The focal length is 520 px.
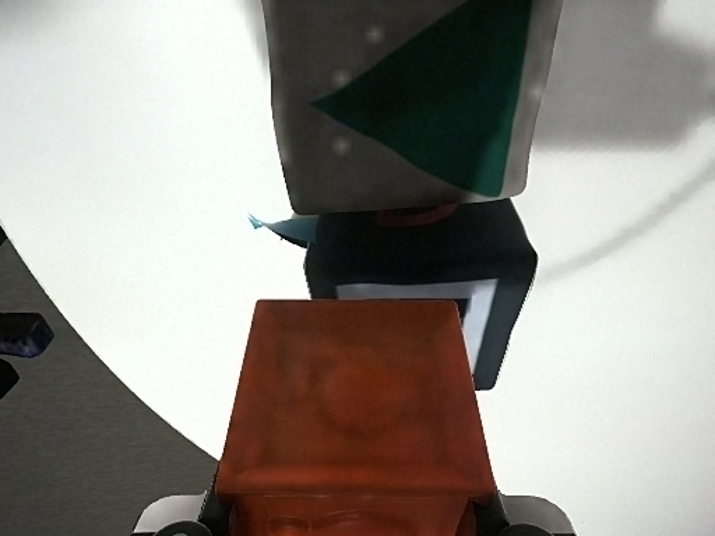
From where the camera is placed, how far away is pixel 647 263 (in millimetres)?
282

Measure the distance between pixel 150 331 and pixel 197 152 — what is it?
12.9cm

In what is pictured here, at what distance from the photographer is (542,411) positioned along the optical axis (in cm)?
37.1

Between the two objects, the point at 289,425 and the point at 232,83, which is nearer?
the point at 289,425

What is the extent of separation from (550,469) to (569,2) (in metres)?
0.360

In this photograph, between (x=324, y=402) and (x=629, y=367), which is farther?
(x=629, y=367)

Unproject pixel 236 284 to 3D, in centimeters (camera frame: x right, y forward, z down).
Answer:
(-6.7, 28.7, 0.9)

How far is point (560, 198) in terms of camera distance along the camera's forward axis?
25.4 centimetres

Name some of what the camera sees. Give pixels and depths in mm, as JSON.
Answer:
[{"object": "small red-orange cube toy", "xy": [323, 443], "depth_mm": 108}]

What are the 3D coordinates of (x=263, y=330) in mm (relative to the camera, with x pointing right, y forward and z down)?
(-23, 129, 15)

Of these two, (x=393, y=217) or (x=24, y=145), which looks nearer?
(x=393, y=217)

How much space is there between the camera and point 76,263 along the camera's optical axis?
276mm

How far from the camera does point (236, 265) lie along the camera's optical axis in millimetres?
279

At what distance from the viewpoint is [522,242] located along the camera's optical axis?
7.05 inches

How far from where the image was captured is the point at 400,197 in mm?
162

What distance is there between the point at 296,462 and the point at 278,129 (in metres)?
0.091

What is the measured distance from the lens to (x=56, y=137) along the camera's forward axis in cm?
22.9

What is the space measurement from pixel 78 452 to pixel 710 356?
194.1 centimetres
